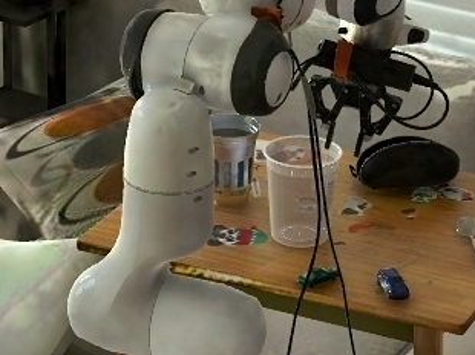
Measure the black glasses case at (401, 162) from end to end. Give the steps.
Real size ~ 16.4 cm
Edges: (355, 164), (459, 160)
Size in the image = sqrt((459 - 355)**2 + (164 - 160)**2) = 104 px
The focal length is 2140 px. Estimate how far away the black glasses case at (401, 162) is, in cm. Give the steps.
Distance = focal length * real size / size in the image = 2140 * 16.4 / 104 = 337.5 cm
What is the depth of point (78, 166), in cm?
428.7
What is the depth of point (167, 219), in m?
2.558
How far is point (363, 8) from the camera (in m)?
2.899
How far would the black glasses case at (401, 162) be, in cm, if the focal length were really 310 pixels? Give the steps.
Distance = focal length * real size / size in the image = 310 * 16.4 / 104 = 48.9 cm
